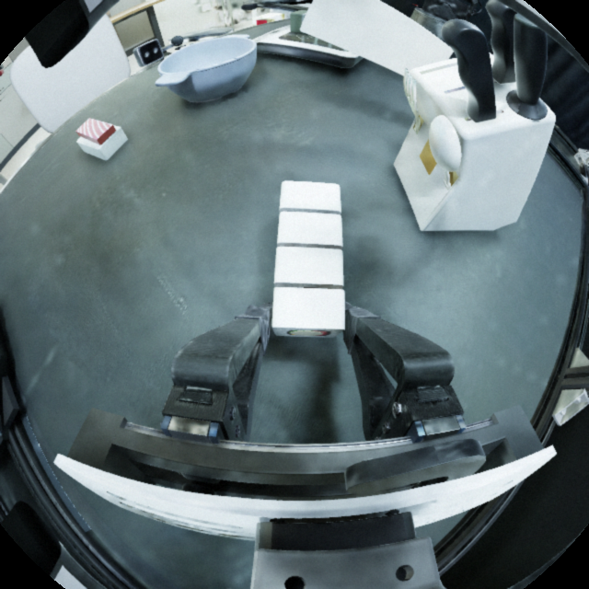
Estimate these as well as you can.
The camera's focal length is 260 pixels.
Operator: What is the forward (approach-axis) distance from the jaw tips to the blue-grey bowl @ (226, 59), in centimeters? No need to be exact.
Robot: 25 cm
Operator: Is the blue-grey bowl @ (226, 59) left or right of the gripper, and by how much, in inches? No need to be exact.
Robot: Left 4 in
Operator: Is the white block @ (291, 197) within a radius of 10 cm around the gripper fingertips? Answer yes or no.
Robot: Yes
